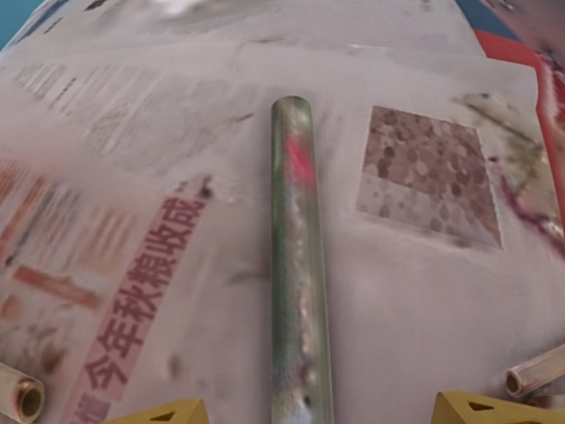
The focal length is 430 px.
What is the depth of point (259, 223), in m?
0.20
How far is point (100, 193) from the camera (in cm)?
20.6
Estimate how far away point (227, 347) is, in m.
0.17
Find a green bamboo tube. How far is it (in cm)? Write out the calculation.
Location: (293, 203)
Endpoints: (270, 271), (324, 270)
Size in pixels = √((324 − 270)² + (271 − 270)²) = 54 px
Actual size ≈ 2.1 cm
Depth = focal length × actual size ÷ size in pixels = 430 × 2.1 ÷ 54 = 16.7 cm
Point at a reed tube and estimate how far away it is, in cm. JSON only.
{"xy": [25, 399], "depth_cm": 15.2}
